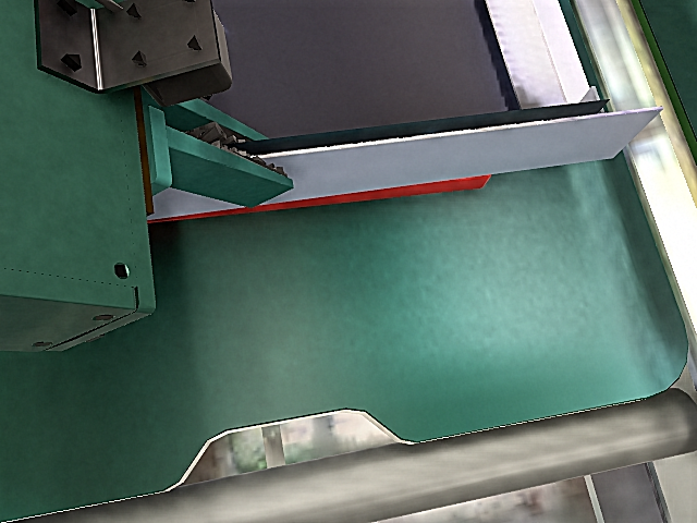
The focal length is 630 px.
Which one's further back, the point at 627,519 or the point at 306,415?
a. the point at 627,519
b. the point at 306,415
a
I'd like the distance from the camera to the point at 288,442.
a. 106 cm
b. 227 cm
a
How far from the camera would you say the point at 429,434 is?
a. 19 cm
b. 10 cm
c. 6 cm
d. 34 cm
d
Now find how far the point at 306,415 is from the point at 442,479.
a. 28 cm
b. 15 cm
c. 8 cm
c
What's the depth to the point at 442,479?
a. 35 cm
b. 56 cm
a
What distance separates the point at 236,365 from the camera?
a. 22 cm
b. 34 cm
b
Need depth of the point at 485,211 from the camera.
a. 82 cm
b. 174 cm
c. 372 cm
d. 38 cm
d
